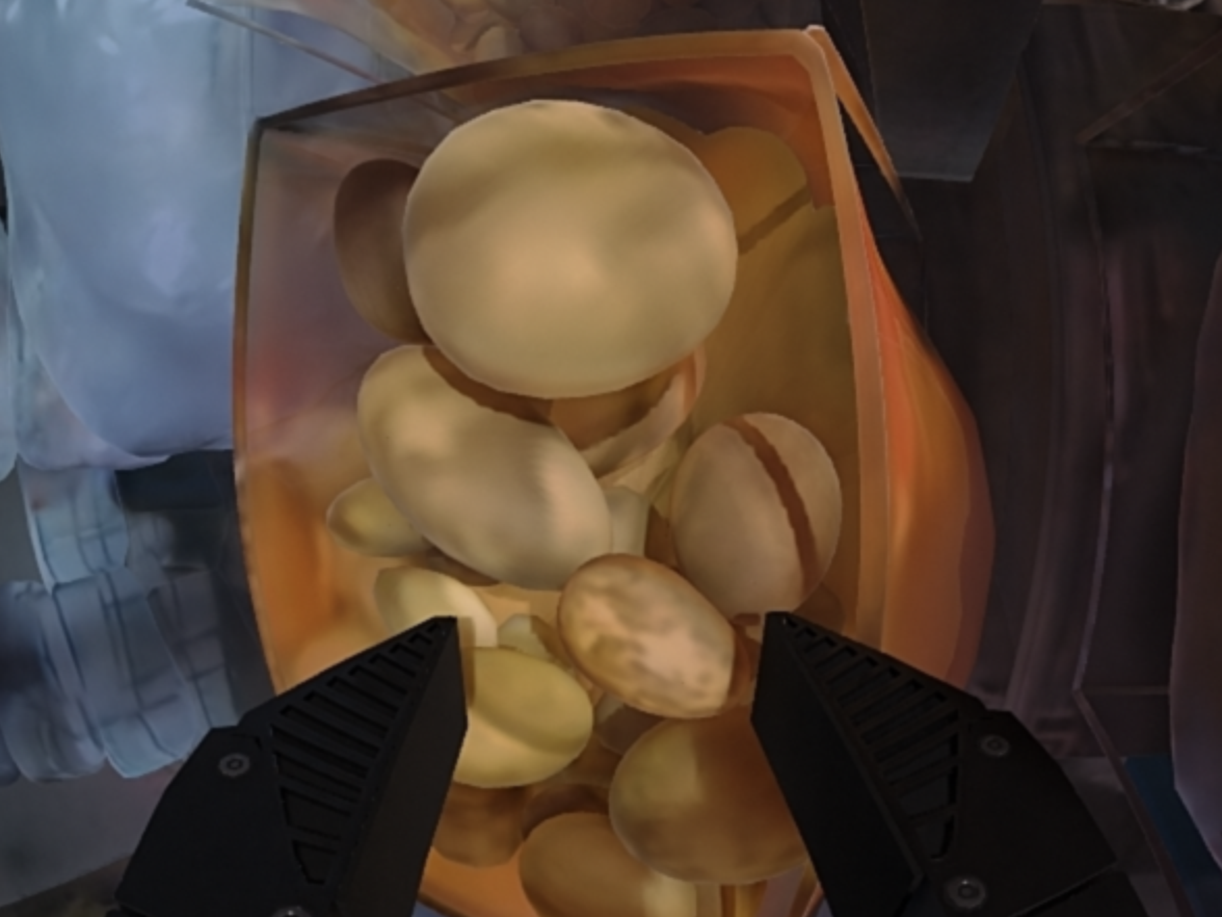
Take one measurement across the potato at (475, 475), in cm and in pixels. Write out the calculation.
Real span ≈ 4.4 cm
Opposite edges: (423, 534), (536, 407)
Apparent span = √((536 - 423)² + (534 - 407)²) = 170 px
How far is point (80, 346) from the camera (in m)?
0.449
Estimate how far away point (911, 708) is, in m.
0.070
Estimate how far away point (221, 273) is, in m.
0.470
